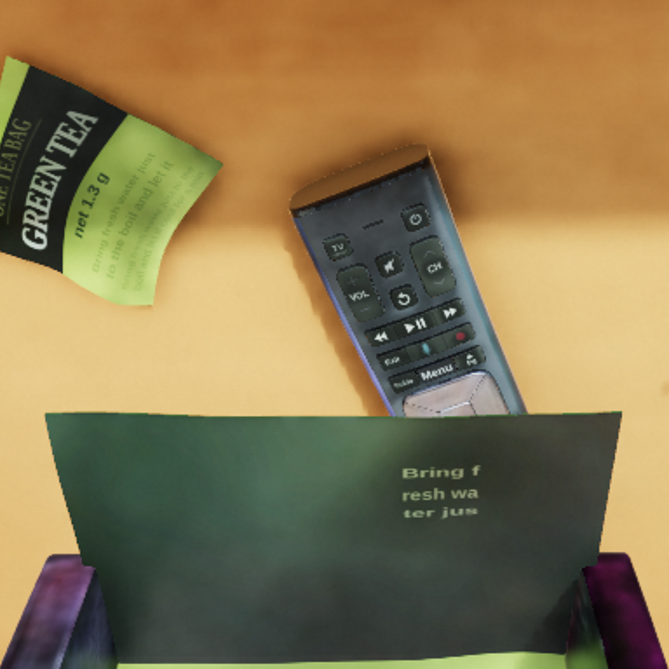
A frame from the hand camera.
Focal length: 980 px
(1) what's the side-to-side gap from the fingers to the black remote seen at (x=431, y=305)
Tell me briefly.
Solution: Looks like 2.4 cm to the right.
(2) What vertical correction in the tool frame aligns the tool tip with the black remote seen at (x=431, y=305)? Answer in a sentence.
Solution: It's 4.8 cm down in the gripper's frame.
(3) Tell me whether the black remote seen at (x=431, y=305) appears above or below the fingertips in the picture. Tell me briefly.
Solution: In the picture, the black remote seen at (x=431, y=305) is above the fingertips.
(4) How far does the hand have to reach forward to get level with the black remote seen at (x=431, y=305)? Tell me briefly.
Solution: 18.9 cm from the fingertips.
